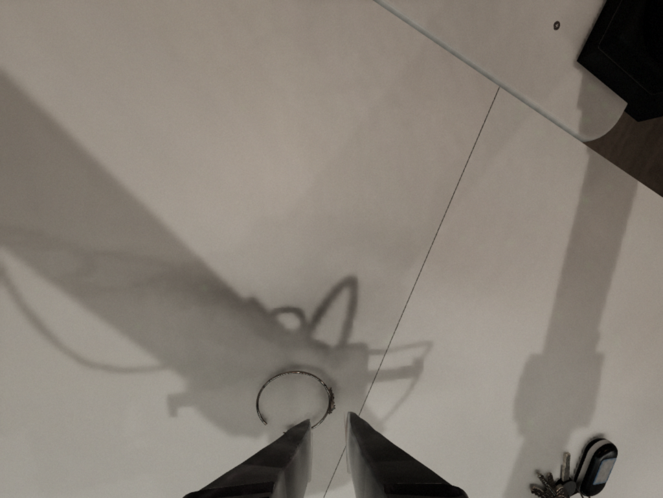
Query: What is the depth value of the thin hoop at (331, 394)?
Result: 15.8 centimetres
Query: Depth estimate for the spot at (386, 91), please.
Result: 13.1 centimetres
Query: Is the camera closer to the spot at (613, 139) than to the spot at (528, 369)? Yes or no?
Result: no
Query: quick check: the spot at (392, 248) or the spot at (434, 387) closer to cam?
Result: the spot at (392, 248)
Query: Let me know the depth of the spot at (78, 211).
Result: 11.3 centimetres
